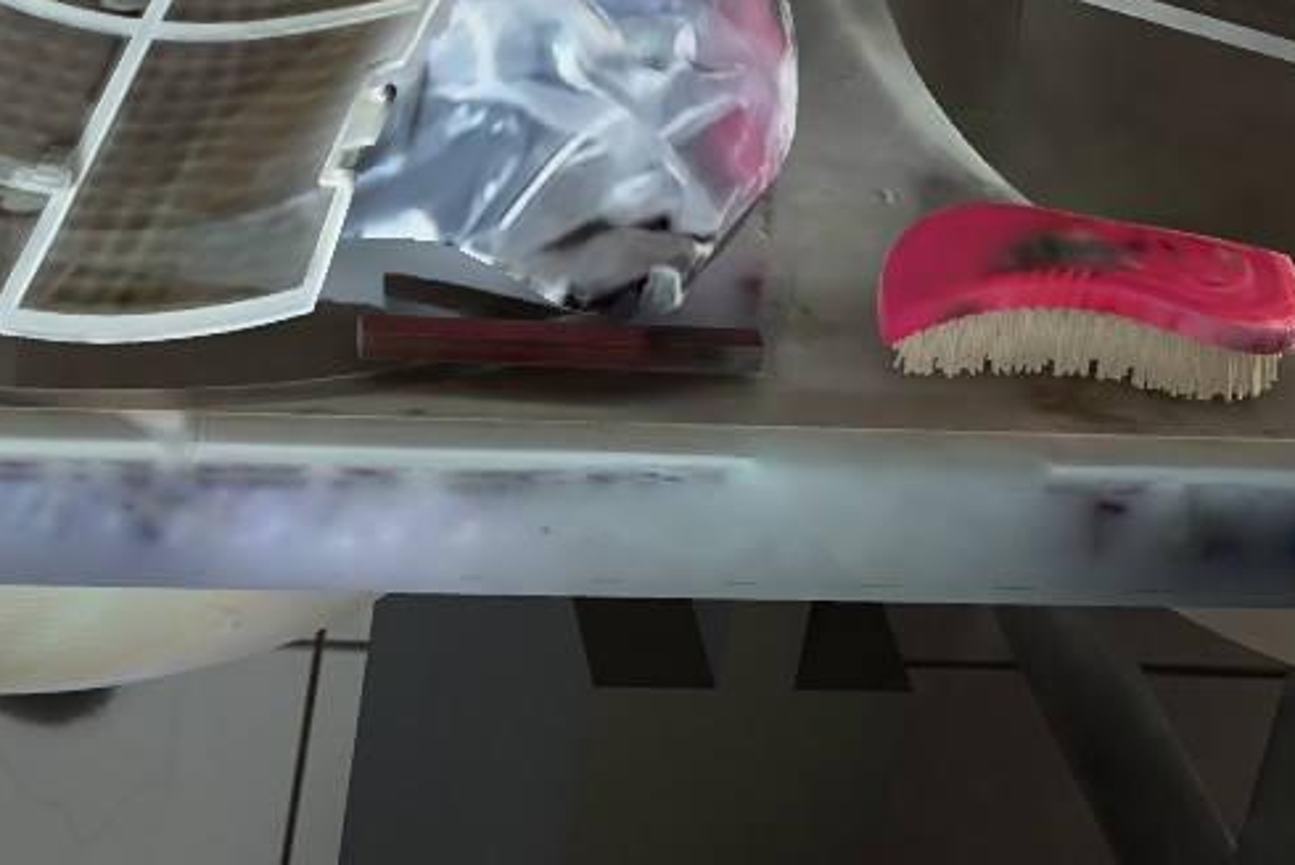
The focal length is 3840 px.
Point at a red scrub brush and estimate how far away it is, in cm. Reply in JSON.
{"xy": [1214, 292], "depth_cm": 98.4}
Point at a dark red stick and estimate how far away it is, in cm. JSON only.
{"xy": [392, 337], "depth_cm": 95.7}
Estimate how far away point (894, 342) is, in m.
0.990
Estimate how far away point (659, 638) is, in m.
1.185
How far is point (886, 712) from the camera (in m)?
1.180
